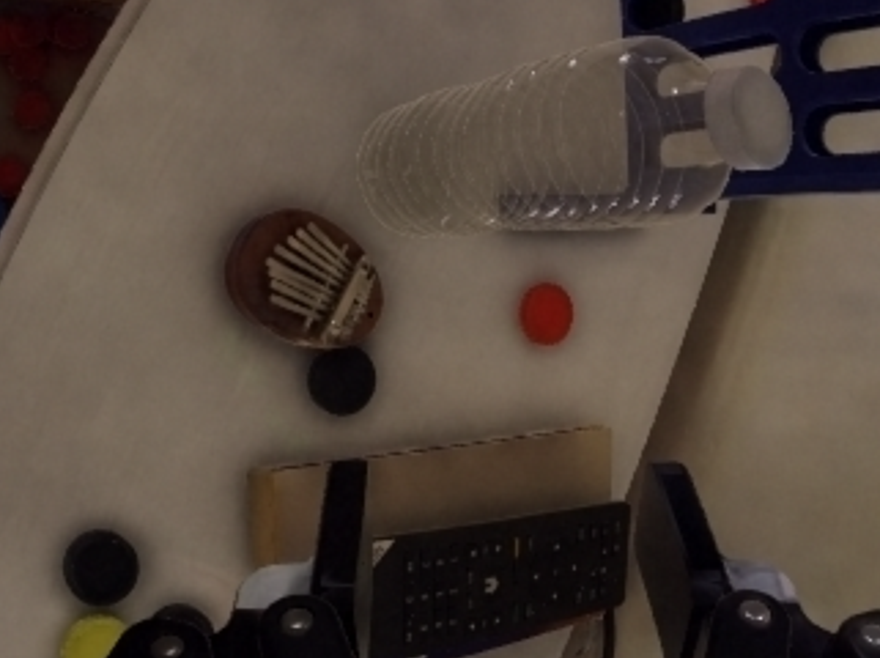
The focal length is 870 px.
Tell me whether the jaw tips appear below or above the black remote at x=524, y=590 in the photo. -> The jaw tips appear above the black remote at x=524, y=590 in the photo.
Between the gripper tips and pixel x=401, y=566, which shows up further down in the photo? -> Pixel x=401, y=566 is further down in the photo.
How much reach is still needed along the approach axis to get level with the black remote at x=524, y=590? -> Looking down the gripper's axis, the fingertips are behind the black remote by 16.4 cm.
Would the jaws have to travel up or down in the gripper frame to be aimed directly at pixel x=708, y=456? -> To aim directly at pixel x=708, y=456, the end effector must shift, in its own frame, down.
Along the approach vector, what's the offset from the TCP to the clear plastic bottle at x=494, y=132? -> To be level with the clear plastic bottle at x=494, y=132, the gripper must still advance 16.1 cm.
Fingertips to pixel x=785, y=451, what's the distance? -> The gap between the jaw tips and pixel x=785, y=451 is about 36.4 cm.
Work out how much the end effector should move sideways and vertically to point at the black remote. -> Depth aside, aligning with the black remote needs a move of 2.7 cm right and 17.4 cm down.
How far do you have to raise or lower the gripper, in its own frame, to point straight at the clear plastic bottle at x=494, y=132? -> In the wrist camera image, the vertical offset of the clear plastic bottle at x=494, y=132 from the gripper's pointing line is 3.5 cm up.
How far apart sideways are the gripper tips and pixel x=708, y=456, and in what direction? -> The horizontal offset in the image from the tool tip to pixel x=708, y=456 is 15.4 cm right.
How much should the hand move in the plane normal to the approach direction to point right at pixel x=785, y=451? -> The in-plane displacement from the gripper axis to pixel x=785, y=451 amounts to 18.8 cm right and 16.4 cm down.
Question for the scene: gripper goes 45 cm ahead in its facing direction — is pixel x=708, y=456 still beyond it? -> No
